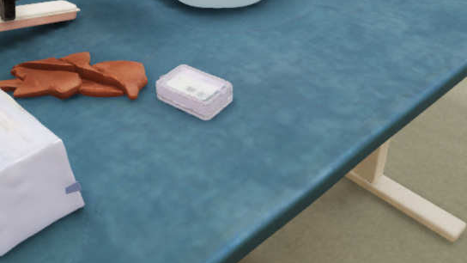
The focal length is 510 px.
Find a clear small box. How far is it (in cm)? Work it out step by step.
Location: (197, 99)
Opposite edges: (159, 78), (227, 105)
Span in the image = √((227 - 159)² + (105 - 78)²) = 73 px
Real span ≈ 9.8 cm
Distance = focal length × real span / span in the image = 510 × 9.8 / 73 = 68.5 cm
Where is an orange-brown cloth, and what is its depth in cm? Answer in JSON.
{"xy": [32, 84], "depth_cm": 71.6}
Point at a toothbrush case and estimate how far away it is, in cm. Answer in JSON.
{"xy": [20, 24], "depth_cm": 81.6}
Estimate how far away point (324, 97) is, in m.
0.671
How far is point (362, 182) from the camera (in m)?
1.574
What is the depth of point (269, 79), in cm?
71.3
